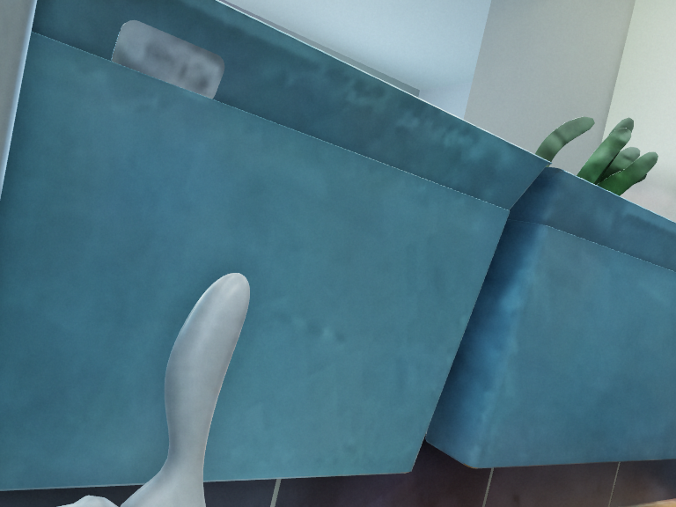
Could you check which is nearer to the camera, the point at [146, 367] or the tap lever at [212, 344]? Tell me briefly. Answer: I'd say the tap lever at [212, 344].
depth from camera for the point at [551, 385]
Tell me briefly. Answer: It's 9.9 inches away.
Is the point at [650, 475] more than 6.5 inches from where the picture was taken? (Y/N) Answer: Y
Distance of the point at [236, 288] from the lens? Tell me briefly. Answer: It's 4.3 inches away.
If you measured from the camera, would the point at [86, 13] or the point at [331, 385] be closer? Tell me briefly. Answer: The point at [86, 13] is nearer the lens.
What's the distance between the tap lever at [212, 344] and the point at [551, 385]? Tell me briefly. Answer: Roughly 7.4 inches in a straight line.
How distant is the point at [355, 488] from the point at [146, 367]? Tell me briefly. Answer: They're about 5.2 inches apart.
